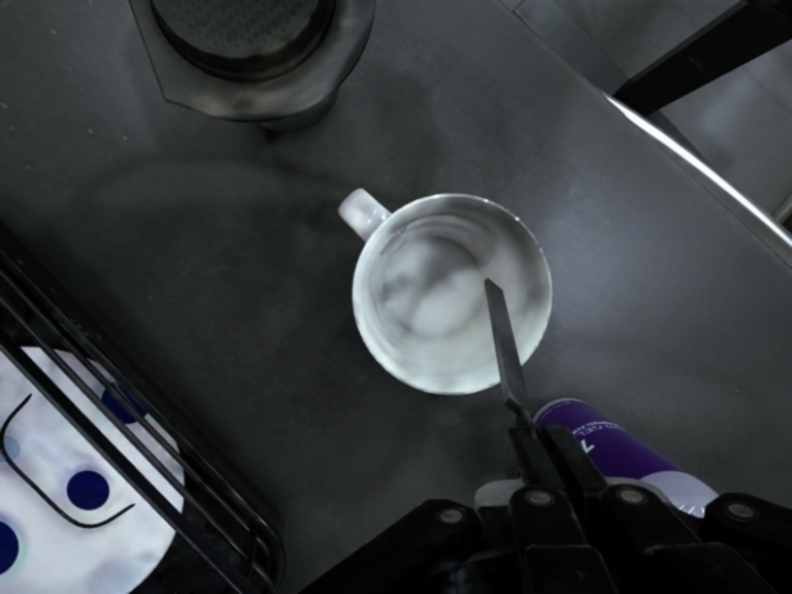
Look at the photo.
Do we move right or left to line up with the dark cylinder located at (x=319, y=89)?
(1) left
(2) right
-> 1
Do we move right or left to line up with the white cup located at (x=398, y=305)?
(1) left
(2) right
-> 1
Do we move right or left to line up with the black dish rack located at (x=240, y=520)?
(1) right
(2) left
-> 2
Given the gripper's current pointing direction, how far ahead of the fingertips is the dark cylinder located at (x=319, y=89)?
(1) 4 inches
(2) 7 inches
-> 1
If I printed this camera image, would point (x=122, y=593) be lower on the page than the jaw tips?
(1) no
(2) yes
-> 2
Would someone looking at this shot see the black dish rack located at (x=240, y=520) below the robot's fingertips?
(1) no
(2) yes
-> 2
